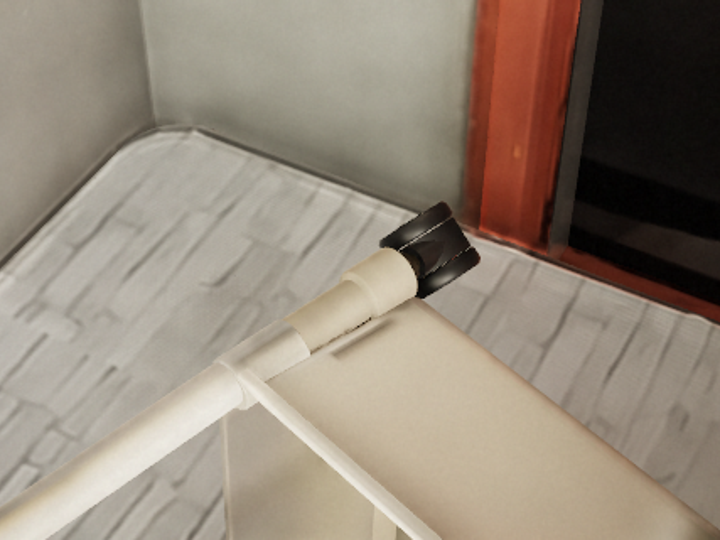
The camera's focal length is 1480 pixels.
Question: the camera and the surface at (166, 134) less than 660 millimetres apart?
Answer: No

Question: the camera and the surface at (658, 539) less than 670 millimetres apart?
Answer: Yes

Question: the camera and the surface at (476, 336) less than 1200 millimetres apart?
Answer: Yes

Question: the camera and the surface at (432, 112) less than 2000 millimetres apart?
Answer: Yes

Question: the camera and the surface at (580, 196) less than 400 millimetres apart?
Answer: No

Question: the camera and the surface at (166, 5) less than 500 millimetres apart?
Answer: No

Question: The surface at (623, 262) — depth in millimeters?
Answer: Approximately 928 millimetres.

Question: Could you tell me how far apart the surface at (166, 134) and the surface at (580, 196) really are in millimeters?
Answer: The distance is about 274 millimetres.

